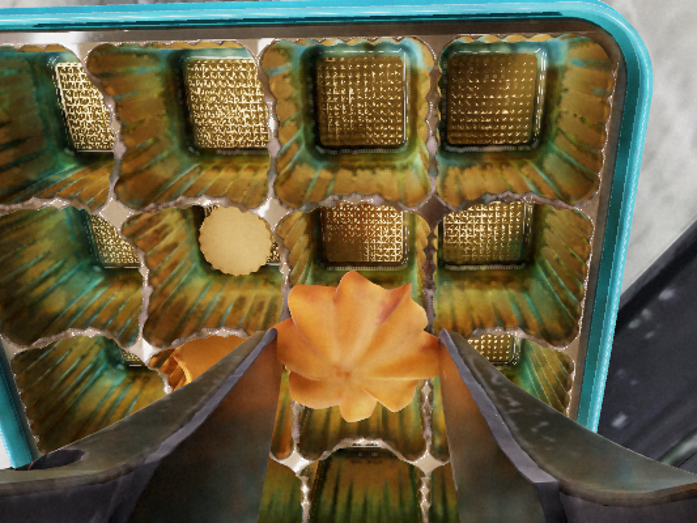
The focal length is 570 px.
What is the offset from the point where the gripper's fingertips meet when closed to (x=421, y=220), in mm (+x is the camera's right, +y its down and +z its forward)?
(20, -29, 25)

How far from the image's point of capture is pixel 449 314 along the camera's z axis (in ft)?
0.594

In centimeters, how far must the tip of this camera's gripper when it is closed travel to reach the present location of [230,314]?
5.9

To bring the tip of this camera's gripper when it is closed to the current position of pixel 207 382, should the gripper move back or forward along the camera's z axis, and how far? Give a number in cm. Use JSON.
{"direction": "back", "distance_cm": 3.4}

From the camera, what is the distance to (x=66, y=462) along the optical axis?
7.8 centimetres

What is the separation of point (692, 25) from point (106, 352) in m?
0.239

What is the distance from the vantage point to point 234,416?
110 millimetres

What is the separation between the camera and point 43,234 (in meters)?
0.191

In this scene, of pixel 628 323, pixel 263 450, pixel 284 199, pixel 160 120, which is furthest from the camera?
pixel 628 323

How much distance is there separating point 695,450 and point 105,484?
25.1 cm

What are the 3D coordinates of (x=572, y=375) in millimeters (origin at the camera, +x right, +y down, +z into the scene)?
(67, 34, 166)

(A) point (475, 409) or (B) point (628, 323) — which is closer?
(A) point (475, 409)

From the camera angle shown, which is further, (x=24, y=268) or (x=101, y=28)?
(x=24, y=268)

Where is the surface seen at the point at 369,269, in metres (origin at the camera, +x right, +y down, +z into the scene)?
(0.008, 0.003, 0.209)

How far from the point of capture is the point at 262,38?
13.5 centimetres

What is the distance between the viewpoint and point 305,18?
0.179 m

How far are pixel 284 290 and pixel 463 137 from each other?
0.258 feet

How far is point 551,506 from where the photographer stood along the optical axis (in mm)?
60

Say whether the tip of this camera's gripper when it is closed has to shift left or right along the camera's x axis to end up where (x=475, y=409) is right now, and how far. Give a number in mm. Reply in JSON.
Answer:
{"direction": "right", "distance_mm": 20}

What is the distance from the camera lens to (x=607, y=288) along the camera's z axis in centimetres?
15.8

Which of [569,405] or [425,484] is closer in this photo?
[569,405]

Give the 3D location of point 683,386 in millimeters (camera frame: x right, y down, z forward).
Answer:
(136, 51, 224)

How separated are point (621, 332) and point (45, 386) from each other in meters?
0.209

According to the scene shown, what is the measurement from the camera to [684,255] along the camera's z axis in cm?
20.6

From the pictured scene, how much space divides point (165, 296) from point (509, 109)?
0.415ft

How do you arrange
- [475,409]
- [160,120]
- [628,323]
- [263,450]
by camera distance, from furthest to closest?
[628,323] > [160,120] > [263,450] > [475,409]

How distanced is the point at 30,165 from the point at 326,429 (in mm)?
129
